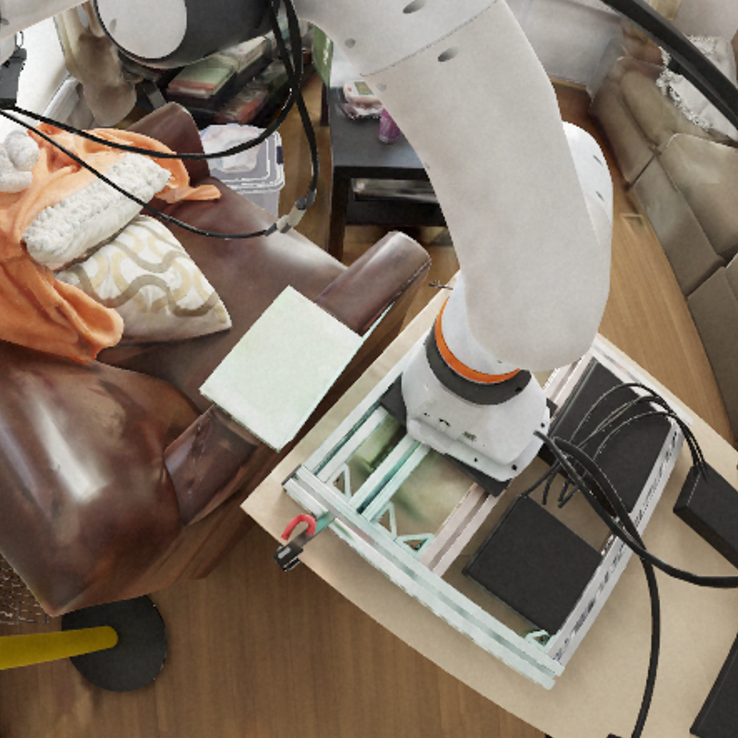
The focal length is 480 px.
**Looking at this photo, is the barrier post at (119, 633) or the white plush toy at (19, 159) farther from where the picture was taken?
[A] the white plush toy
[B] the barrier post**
[B] the barrier post

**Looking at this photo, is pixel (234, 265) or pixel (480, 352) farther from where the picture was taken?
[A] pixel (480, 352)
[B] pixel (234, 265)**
[B] pixel (234, 265)

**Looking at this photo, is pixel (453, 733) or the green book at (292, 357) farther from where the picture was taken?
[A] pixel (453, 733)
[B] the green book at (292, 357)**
[A] pixel (453, 733)

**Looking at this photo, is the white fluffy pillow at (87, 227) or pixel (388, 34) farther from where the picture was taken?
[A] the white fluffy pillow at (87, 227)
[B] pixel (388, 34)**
[A] the white fluffy pillow at (87, 227)

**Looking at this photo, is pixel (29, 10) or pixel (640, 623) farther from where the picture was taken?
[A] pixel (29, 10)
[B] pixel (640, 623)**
[B] pixel (640, 623)

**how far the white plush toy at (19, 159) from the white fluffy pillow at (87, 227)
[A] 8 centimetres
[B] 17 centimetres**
[B] 17 centimetres

